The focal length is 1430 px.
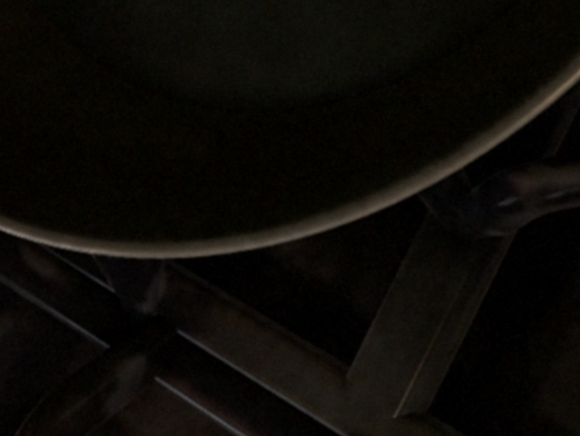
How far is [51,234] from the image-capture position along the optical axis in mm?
232

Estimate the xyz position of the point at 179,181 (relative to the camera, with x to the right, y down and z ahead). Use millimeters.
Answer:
(-19, -6, 251)

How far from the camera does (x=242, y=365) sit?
28.8 centimetres

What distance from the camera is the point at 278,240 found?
0.215 m

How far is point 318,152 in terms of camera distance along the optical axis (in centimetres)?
24.6

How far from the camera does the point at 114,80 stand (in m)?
0.276

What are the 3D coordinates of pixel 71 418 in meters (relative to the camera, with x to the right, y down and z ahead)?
(-0.042, 0.038, 0.276)

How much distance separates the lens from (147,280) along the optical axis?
0.965 feet

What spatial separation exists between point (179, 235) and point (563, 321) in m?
0.112

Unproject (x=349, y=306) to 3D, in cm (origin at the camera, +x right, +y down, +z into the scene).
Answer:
(1.4, 2.0, 32.7)

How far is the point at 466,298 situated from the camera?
0.891 ft

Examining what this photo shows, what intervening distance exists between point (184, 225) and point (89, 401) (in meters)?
0.062

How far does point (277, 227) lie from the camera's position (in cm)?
21.5

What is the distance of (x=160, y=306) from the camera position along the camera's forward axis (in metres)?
0.298
